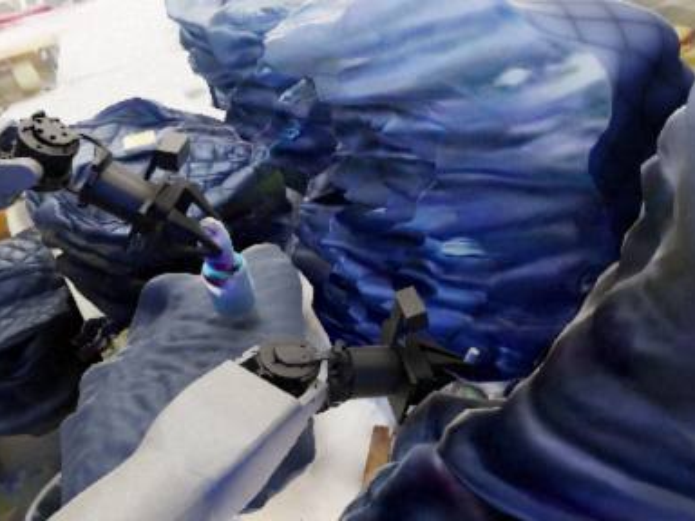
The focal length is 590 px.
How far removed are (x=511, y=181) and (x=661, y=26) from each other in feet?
0.71

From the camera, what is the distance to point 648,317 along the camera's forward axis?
43.4 centimetres

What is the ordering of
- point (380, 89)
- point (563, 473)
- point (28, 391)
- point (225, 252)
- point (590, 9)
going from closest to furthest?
point (563, 473) < point (380, 89) < point (590, 9) < point (225, 252) < point (28, 391)

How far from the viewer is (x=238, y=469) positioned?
1.612 ft

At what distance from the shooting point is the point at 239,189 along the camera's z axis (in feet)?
3.19

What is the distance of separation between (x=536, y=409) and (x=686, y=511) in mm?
124

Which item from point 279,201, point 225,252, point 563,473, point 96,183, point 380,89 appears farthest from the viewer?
point 279,201

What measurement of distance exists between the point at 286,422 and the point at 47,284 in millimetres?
1026

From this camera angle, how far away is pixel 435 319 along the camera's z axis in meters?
0.70

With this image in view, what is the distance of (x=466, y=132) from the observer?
0.59m

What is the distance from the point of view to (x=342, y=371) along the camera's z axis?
615mm

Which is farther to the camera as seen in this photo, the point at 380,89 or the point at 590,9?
the point at 590,9

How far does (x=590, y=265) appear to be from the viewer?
656 mm

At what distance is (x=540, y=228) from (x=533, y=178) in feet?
0.26

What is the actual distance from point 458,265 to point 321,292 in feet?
0.95

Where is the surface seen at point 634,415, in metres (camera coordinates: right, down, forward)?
(0.207, 0.112, 0.411)

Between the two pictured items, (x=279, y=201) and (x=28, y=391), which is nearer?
(x=279, y=201)

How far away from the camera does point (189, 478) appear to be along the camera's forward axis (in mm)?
474

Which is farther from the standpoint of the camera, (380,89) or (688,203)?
(380,89)

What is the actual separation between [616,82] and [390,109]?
0.25m

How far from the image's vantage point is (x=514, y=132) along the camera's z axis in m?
0.56

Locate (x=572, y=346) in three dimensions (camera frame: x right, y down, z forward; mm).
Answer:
(184, 70, 468)

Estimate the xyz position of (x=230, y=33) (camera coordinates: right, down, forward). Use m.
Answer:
(-0.203, -0.397, 1.043)
